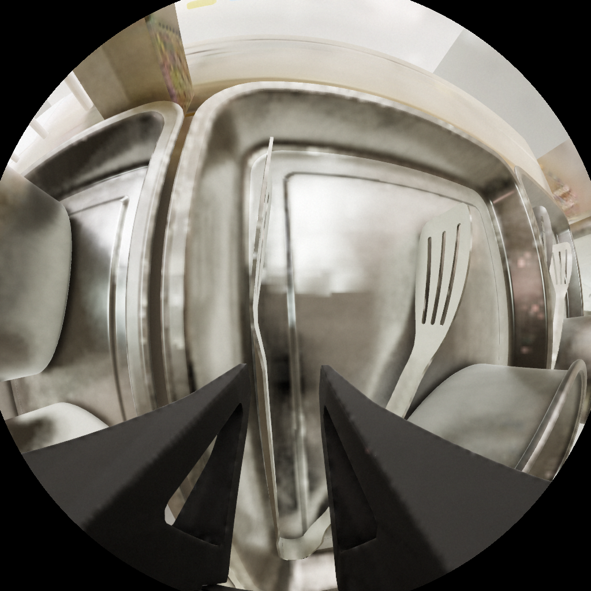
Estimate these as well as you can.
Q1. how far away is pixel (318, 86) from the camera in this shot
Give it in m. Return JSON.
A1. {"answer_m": 0.094}

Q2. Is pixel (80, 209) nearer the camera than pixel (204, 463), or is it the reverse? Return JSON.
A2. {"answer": "pixel (204, 463)"}

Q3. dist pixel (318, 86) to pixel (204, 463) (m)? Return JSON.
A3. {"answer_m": 0.210}

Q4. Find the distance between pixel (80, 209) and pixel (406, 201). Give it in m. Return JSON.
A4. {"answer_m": 0.257}

